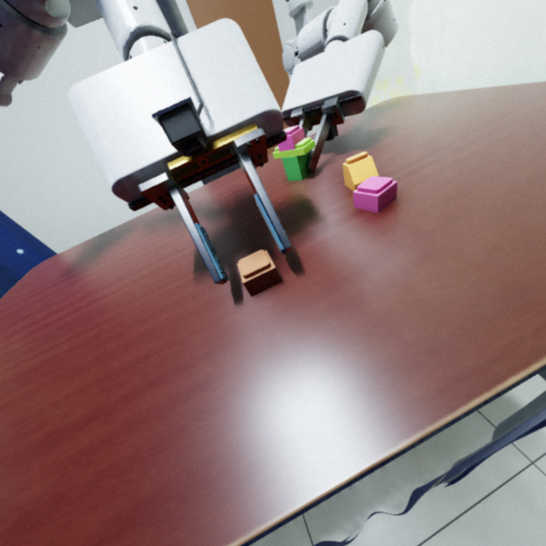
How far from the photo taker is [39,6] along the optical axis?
0.223m

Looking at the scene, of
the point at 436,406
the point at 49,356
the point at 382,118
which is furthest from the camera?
the point at 382,118

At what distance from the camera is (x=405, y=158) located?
0.945ft

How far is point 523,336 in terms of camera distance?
0.341 feet

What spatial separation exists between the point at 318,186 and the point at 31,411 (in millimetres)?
393

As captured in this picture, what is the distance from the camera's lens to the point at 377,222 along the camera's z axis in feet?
0.690

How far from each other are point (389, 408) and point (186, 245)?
0.310 meters

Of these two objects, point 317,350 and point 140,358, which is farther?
point 140,358

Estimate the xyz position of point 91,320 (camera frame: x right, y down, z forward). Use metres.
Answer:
(-0.216, 0.057, 0.261)

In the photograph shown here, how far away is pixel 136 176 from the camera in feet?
0.581

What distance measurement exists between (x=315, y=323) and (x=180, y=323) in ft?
0.422

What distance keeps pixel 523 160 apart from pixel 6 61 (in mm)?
582

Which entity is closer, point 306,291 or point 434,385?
point 434,385

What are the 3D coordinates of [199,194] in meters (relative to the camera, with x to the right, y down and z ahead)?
(-0.167, -0.182, 0.503)

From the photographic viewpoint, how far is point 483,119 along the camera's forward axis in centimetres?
29.5

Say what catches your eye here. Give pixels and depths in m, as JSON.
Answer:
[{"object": "brown brick", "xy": [251, 272], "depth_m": 0.183}, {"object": "lime green flat plate", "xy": [300, 145], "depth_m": 0.318}, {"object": "pink brick", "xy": [371, 197], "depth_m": 0.217}]

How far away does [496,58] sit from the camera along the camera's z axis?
366 millimetres

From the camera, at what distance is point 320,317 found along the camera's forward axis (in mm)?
154
